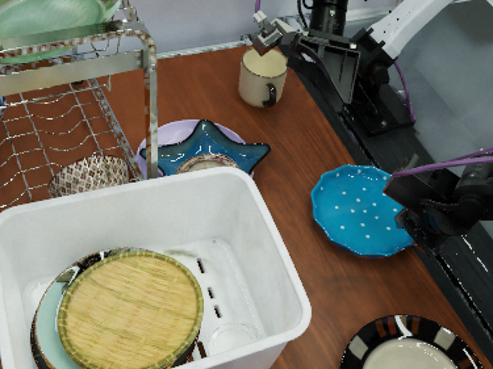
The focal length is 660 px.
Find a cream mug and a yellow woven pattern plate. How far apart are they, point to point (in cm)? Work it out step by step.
Cream mug: pixel (258, 86), depth ≈ 124.1 cm
Yellow woven pattern plate: pixel (153, 330), depth ≈ 83.9 cm
Difference in the image plane ≈ 35.8 cm
Depth difference = 124.1 - 83.9 = 40.2 cm
Distance = sqrt(difference in the image plane^2 + depth difference^2) = sqrt(35.8^2 + 40.2^2) = 53.8 cm
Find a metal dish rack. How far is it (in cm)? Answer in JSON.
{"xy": [62, 70], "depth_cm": 74.5}
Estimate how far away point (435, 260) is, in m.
1.137
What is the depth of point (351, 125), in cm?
130.5
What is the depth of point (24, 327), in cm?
85.3
